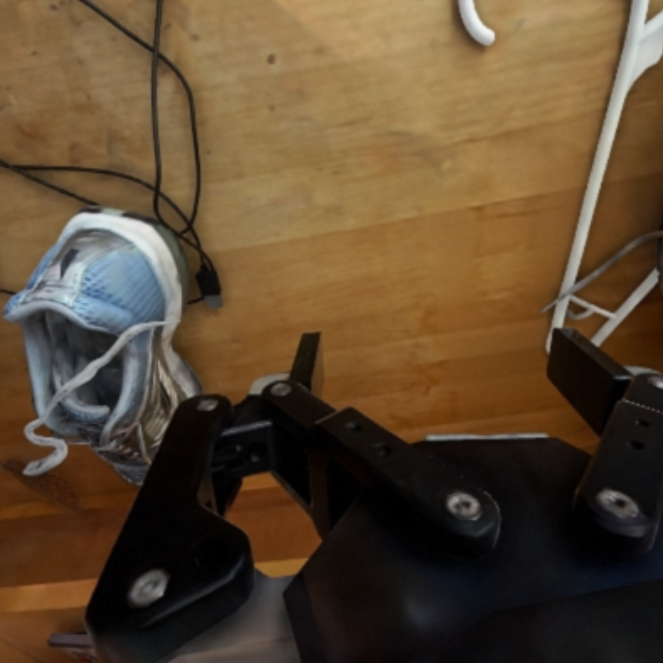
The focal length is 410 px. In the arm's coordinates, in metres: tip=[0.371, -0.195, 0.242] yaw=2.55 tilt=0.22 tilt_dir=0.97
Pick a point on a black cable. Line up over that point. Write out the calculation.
Black cable: at (207, 288)
Spot straight below the gripper: (395, 210)
Offset right in the image ≈ -0.144 m
Offset up in the image ≈ -0.056 m
Image right, in the arm's axes = (cos(yaw), sin(yaw)) = (cos(2.55), sin(2.55)) = (-0.830, 0.558)
Image up, in the arm's axes = (-sin(yaw), cos(yaw)) = (-0.558, -0.830)
Move = offset right × image right + offset up × image up = -0.144 × (-0.830, 0.558) + (-0.056) × (-0.558, -0.830) = (0.151, -0.034) m
New position = tip + move = (0.371, -0.195) + (0.151, -0.034) = (0.522, -0.229) m
Length of the move = √(0.151² + (-0.034)²) = 0.155 m
Lined up to begin with (within 0.02 m)? 0.155 ≥ 0.02, so no
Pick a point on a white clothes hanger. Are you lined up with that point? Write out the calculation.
White clothes hanger: at (635, 61)
Spot straight below the gripper: (395, 210)
Offset right in the image ≈ 0.136 m
Offset up in the image ≈ 0.089 m
Image right, in the arm's axes = (cos(yaw), sin(yaw)) = (cos(2.55), sin(2.55)) = (-0.830, 0.558)
Image up, in the arm's axes = (-sin(yaw), cos(yaw)) = (-0.558, -0.830)
Move = offset right × image right + offset up × image up = 0.136 × (-0.830, 0.558) + 0.089 × (-0.558, -0.830) = (-0.163, 0.002) m
New position = tip + move = (0.371, -0.195) + (-0.163, 0.002) = (0.208, -0.193) m
Length of the move = √((-0.163)² + 0.002²) = 0.163 m
Lined up (within 0.02 m)? 0.163 ≥ 0.02, so no
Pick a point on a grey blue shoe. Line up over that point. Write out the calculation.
Grey blue shoe: at (106, 377)
Spot straight below the gripper: (395, 210)
Offset right in the image ≈ -0.250 m
Offset up in the image ≈ -0.141 m
Image right, in the arm's axes = (cos(yaw), sin(yaw)) = (cos(2.55), sin(2.55)) = (-0.830, 0.558)
Image up, in the arm's axes = (-sin(yaw), cos(yaw)) = (-0.558, -0.830)
Move = offset right × image right + offset up × image up = -0.250 × (-0.830, 0.558) + (-0.141) × (-0.558, -0.830) = (0.286, -0.022) m
New position = tip + move = (0.371, -0.195) + (0.286, -0.022) = (0.657, -0.217) m
Length of the move = √(0.286² + (-0.022)²) = 0.287 m
Lined up to begin with (within 0.02 m)? 0.287 ≥ 0.02, so no
